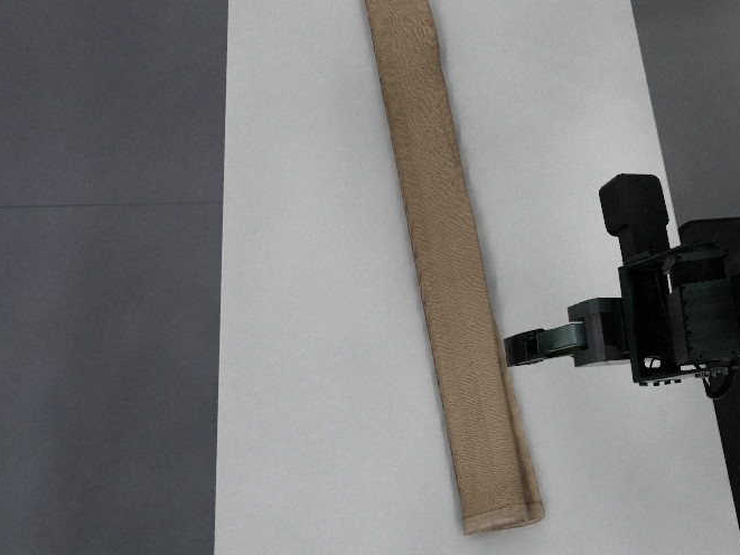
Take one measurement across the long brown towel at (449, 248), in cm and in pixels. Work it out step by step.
Actual size ≈ 8.5 cm
Edges: (413, 255), (479, 243)
Apparent size = √((479 - 413)² + (255 - 243)²) = 67 px
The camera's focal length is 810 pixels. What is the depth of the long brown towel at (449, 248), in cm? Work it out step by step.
Depth = focal length · actual size / apparent size = 810 · 8.5 / 67 = 102.8 cm
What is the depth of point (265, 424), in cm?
94.6
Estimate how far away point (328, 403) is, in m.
0.96
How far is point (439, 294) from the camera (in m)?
1.00
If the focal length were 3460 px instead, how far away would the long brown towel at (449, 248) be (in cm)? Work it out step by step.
Depth = focal length · actual size / apparent size = 3460 · 8.5 / 67 = 439.0 cm
